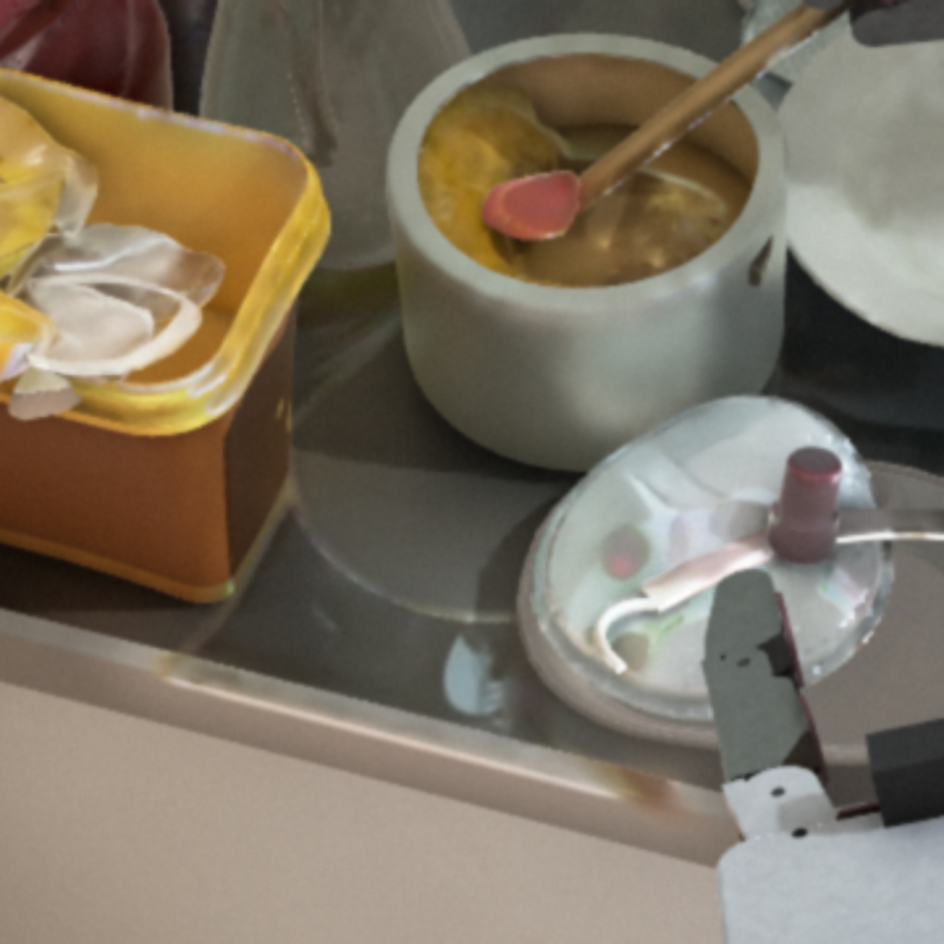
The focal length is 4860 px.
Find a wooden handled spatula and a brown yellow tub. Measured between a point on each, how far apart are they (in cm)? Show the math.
Wooden handled spatula: pixel (528, 200), depth ≈ 208.9 cm
Brown yellow tub: pixel (30, 336), depth ≈ 190.4 cm
Gap in the image plane ≈ 20.1 cm
Depth gap = 208.9 − 190.4 = 18.5 cm
Straight-line distance = √(gap in the image plane² + depth gap²) = √(20.1² + 18.5²) = 27.3 cm
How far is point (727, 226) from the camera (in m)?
2.12
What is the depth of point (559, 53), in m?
2.13
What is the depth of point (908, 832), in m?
1.59
